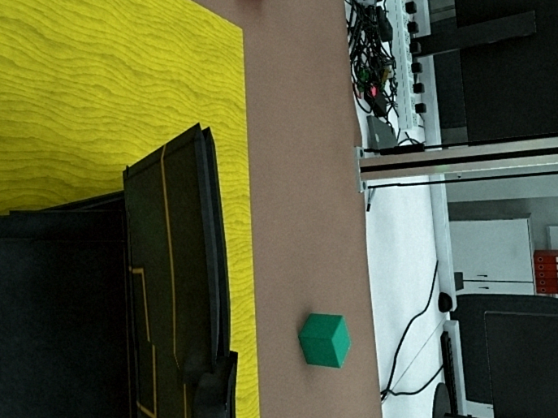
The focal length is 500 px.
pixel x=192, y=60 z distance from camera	0.370 m
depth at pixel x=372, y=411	0.927 m
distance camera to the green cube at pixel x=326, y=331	0.677 m
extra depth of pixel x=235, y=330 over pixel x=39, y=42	0.150 m
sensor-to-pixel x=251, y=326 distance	0.424 m
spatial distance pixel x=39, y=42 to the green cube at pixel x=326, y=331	0.529 m
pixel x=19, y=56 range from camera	0.241 m
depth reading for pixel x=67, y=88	0.267 m
